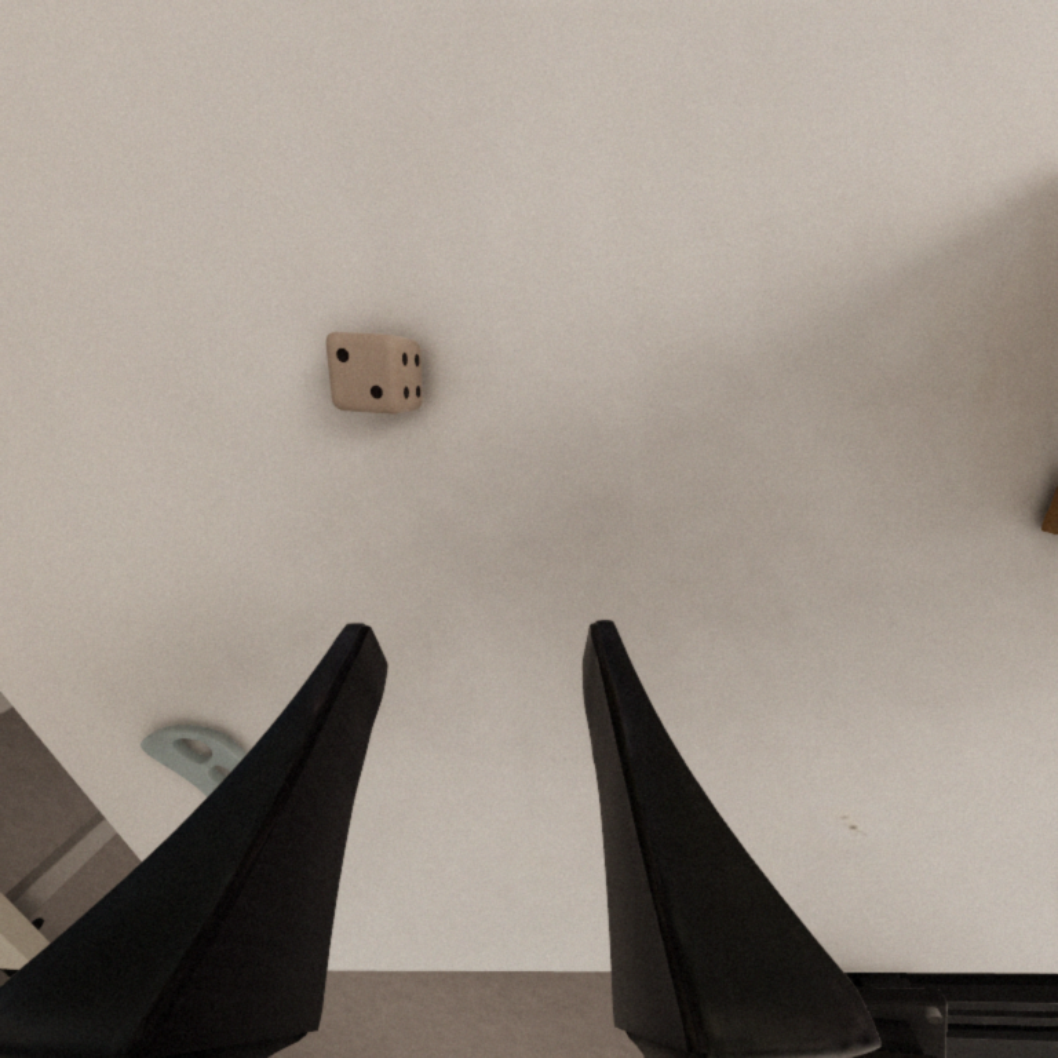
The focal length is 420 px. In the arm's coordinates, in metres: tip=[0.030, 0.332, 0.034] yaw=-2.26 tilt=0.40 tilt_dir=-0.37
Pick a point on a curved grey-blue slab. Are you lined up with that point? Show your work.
Curved grey-blue slab: at (160, 751)
Going straight down, the gripper lands at: (530, 524)
Error right in the picture ~ -0.264 m
Error up in the picture ~ -0.179 m
Picture right, in the arm's axes = (cos(yaw), sin(yaw)) = (cos(-2.26), sin(-2.26)) = (-0.636, -0.772)
Picture up, in the arm's axes = (-sin(yaw), cos(yaw)) = (0.772, -0.636)
Move = error right * picture right + error up * picture up = -0.264 * (-0.636, -0.772) + (-0.179) * (0.772, -0.636) = (0.030, 0.318) m
New position = tip + move = (0.030, 0.332) + (0.030, 0.318) = (0.060, 0.650) m
Length of the move = sqrt(0.030**2 + 0.318**2) = 0.319 m
Lined up (within 0.02 m)? 0.319 >= 0.02, so no
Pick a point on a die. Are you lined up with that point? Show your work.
Die: at (397, 374)
Going straight down, the gripper lands at: (530, 524)
Error right in the picture ~ -0.048 m
Error up in the picture ~ 0.071 m
Picture right, in the arm's axes = (cos(yaw), sin(yaw)) = (cos(-2.26), sin(-2.26)) = (-0.636, -0.772)
Picture up, in the arm's axes = (-sin(yaw), cos(yaw)) = (0.772, -0.636)
Move = error right * picture right + error up * picture up = -0.048 * (-0.636, -0.772) + 0.071 * (0.772, -0.636) = (0.085, -0.008) m
New position = tip + move = (0.030, 0.332) + (0.085, -0.008) = (0.115, 0.324) m
Length of the move = sqrt(0.085**2 + (-0.008)**2) = 0.085 m
Lined up (within 0.02 m)? 0.085 >= 0.02, so no
